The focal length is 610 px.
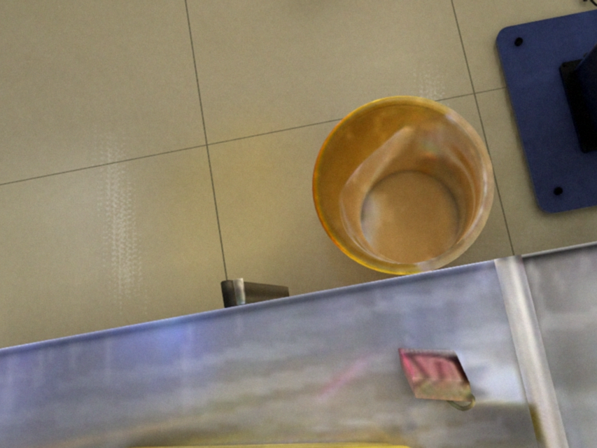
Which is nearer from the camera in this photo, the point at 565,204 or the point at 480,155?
the point at 480,155

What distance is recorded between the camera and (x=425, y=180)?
4.207 ft

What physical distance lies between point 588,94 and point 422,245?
1.461ft

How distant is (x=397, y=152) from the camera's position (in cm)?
117.9

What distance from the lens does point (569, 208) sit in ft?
4.020

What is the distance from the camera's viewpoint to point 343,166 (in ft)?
3.532

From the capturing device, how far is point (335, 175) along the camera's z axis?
3.455ft

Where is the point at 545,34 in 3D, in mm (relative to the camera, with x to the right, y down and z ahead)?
(533, -408, 1299)

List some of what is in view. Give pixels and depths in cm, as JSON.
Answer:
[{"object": "yellow bucket", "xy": [419, 194], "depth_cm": 127.8}, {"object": "small pink block", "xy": [449, 381], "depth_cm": 43.8}]

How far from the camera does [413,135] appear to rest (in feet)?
3.649

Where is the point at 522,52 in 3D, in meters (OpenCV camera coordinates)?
(0.481, -0.368, 1.296)

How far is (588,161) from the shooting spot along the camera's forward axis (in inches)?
48.82

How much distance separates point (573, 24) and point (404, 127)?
1.714 feet

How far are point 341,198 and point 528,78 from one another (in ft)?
1.732

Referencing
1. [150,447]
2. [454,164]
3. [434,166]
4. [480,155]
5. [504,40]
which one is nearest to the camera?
[150,447]

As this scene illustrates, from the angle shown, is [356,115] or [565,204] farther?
[565,204]

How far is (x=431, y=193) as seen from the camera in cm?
127.6

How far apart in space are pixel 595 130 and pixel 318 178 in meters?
0.608
